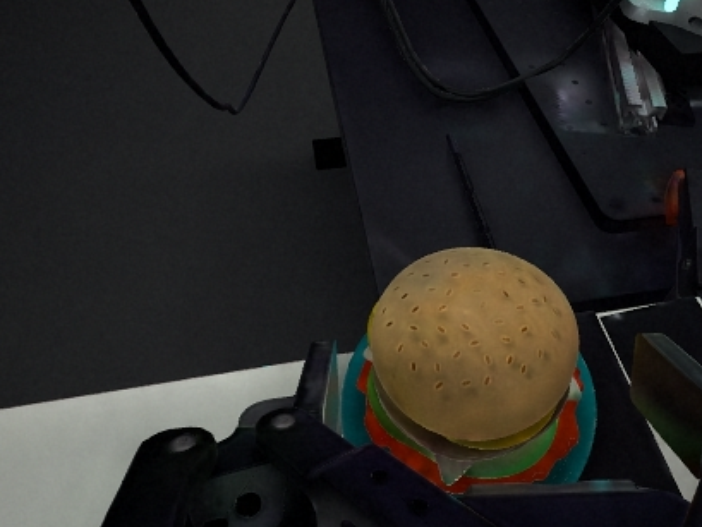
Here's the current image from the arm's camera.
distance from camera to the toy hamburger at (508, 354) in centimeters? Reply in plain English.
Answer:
15 cm or so.
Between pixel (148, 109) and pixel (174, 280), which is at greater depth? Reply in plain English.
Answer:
The more distant is pixel (148, 109).
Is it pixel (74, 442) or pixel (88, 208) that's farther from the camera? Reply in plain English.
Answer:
Pixel (88, 208) is further.
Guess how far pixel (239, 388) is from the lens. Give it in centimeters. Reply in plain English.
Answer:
Looks like 23 cm.
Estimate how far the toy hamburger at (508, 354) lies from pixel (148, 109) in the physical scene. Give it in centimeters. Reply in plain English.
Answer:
The distance is about 169 cm.
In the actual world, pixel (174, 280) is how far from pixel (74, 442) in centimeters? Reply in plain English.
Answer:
Straight line: 107 cm.
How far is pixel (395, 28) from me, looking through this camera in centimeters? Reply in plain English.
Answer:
Its depth is about 46 cm.
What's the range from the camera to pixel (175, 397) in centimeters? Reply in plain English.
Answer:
The camera is 23 cm from pixel (175, 397).
